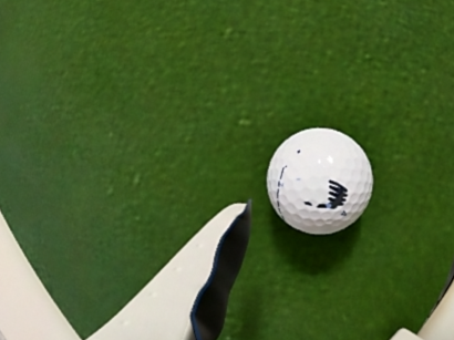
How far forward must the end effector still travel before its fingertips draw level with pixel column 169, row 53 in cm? 8 cm
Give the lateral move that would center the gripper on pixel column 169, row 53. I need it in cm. left: 7 cm
